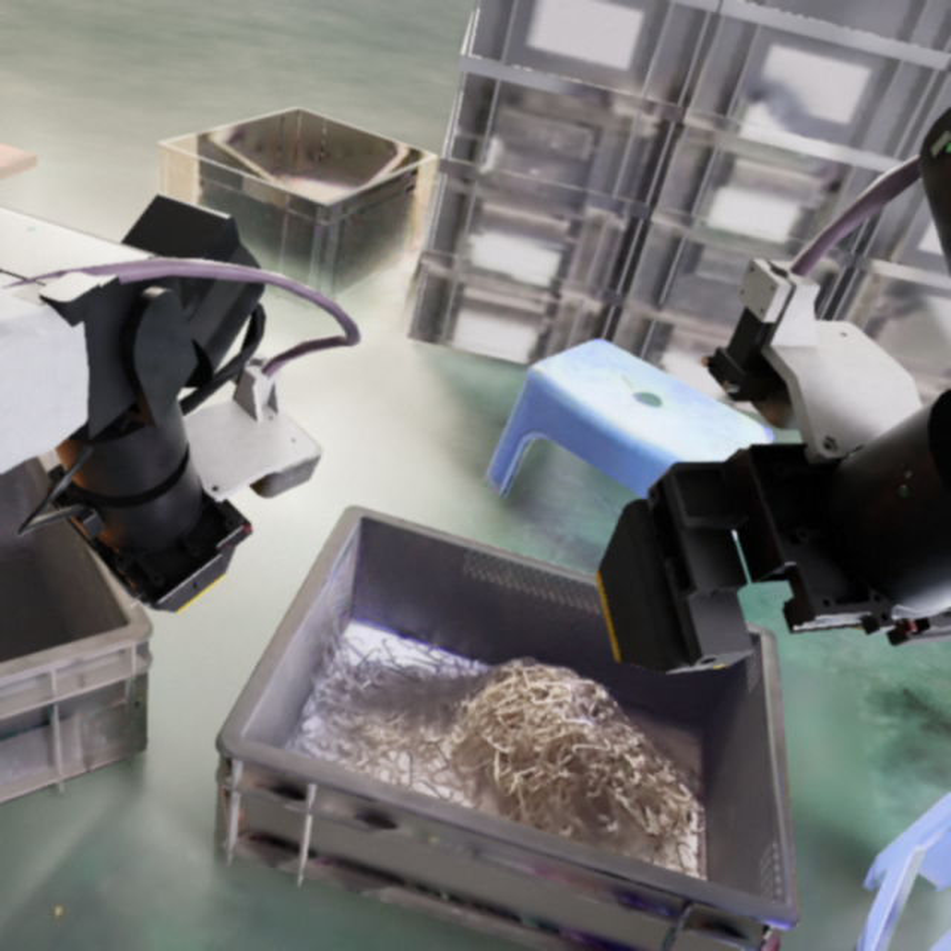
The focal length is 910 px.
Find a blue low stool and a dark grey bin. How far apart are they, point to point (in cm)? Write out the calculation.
Blue low stool: pixel (651, 419), depth ≈ 84.7 cm
Dark grey bin: pixel (526, 615), depth ≈ 70.1 cm
Difference across the image ≈ 20.3 cm
Depth difference = 84.7 - 70.1 = 14.6 cm
Distance = sqrt(difference across the image^2 + depth difference^2) = sqrt(20.3^2 + 14.6^2) = 25.0 cm
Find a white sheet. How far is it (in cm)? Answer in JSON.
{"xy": [410, 703], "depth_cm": 68.1}
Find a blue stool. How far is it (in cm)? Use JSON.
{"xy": [911, 849], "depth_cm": 59.2}
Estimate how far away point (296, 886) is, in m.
0.552
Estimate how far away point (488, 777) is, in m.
0.618
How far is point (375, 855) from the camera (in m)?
0.547
